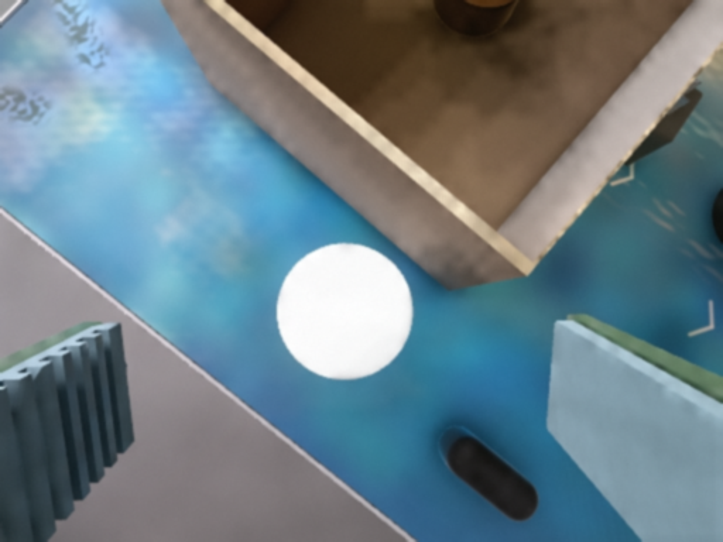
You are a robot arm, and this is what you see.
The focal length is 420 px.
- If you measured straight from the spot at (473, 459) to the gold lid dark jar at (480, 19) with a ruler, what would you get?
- 25.8 cm
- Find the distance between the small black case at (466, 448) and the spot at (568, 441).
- 15.3 cm
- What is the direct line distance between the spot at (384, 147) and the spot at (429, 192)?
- 2.4 cm
